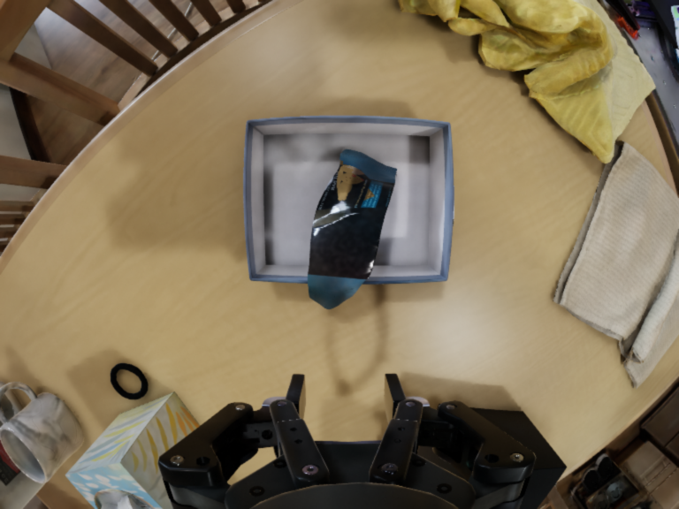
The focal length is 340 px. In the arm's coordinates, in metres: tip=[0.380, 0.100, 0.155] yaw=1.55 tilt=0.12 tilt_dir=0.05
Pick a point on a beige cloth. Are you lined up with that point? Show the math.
Beige cloth: at (637, 301)
Where the gripper would land: (341, 316)
Error right in the image ≈ 0.373 m
Error up in the image ≈ 0.001 m
Image right, in the arm's axes = (cos(yaw), sin(yaw)) = (cos(1.55), sin(1.55)) = (0.021, 1.000)
Image up, in the arm's axes = (-sin(yaw), cos(yaw)) = (-1.000, 0.021)
Move = error right × image right + error up × image up = 0.373 × (0.021, 1.000) + 0.001 × (-1.000, 0.021) = (0.007, 0.373) m
Target = tip + move = (0.380, 0.100) + (0.007, 0.373) = (0.387, 0.473) m
Length of the move = √(0.007² + 0.373²) = 0.373 m
Lined up (within 0.02 m)? 0.373 ≥ 0.02, so no
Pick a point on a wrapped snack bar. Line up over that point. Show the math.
Wrapped snack bar: at (343, 210)
Where the gripper would land: (341, 316)
Error right in the image ≈ 0.000 m
Error up in the image ≈ 0.103 m
Image right, in the arm's axes = (cos(yaw), sin(yaw)) = (cos(1.55), sin(1.55)) = (0.021, 1.000)
Image up, in the arm's axes = (-sin(yaw), cos(yaw)) = (-1.000, 0.021)
Move = error right × image right + error up × image up = 0.000 × (0.021, 1.000) + 0.103 × (-1.000, 0.021) = (-0.103, 0.002) m
Target = tip + move = (0.380, 0.100) + (-0.103, 0.002) = (0.277, 0.102) m
Length of the move = √((-0.103)² + 0.002²) = 0.103 m
Lined up already (within 0.02 m)? 0.103 ≥ 0.02, so no
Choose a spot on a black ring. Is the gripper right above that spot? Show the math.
Black ring: at (123, 366)
Where the gripper would land: (341, 316)
Error right in the image ≈ -0.252 m
Error up in the image ≈ -0.068 m
Image right, in the arm's axes = (cos(yaw), sin(yaw)) = (cos(1.55), sin(1.55)) = (0.021, 1.000)
Image up, in the arm's axes = (-sin(yaw), cos(yaw)) = (-1.000, 0.021)
Move = error right × image right + error up × image up = -0.252 × (0.021, 1.000) + (-0.068) × (-1.000, 0.021) = (0.063, -0.253) m
Target = tip + move = (0.380, 0.100) + (0.063, -0.253) = (0.443, -0.153) m
Length of the move = √(0.063² + (-0.253)²) = 0.261 m
Lined up (within 0.02 m)? 0.261 ≥ 0.02, so no
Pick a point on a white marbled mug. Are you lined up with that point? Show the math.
White marbled mug: at (49, 438)
Where the gripper would land: (341, 316)
Error right in the image ≈ -0.381 m
Error up in the image ≈ -0.169 m
Image right, in the arm's axes = (cos(yaw), sin(yaw)) = (cos(1.55), sin(1.55)) = (0.021, 1.000)
Image up, in the arm's axes = (-sin(yaw), cos(yaw)) = (-1.000, 0.021)
Move = error right × image right + error up × image up = -0.381 × (0.021, 1.000) + (-0.169) × (-1.000, 0.021) = (0.161, -0.385) m
Target = tip + move = (0.380, 0.100) + (0.161, -0.385) = (0.541, -0.285) m
Length of the move = √(0.161² + (-0.385)²) = 0.417 m
Lined up (within 0.02 m)? 0.417 ≥ 0.02, so no
